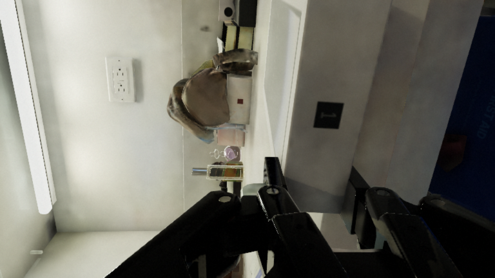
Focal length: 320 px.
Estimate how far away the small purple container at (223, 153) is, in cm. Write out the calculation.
True size ≈ 8.5 cm
Edge pixels: (209, 153), (241, 153)
Size in pixels = 241 − 209 = 32 px
Distance = focal length × true size ÷ size in pixels = 320 × 8.5 ÷ 32 = 85.0 cm
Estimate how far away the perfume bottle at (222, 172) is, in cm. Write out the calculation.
True size ≈ 8.5 cm
Edge pixels: (207, 172), (244, 173)
Size in pixels = √((244 − 207)² + (173 − 172)²) = 37 px
Distance = focal length × true size ÷ size in pixels = 320 × 8.5 ÷ 37 = 73.5 cm
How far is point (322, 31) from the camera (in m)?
0.115
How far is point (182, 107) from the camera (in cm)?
62.1
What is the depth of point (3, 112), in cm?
69.2
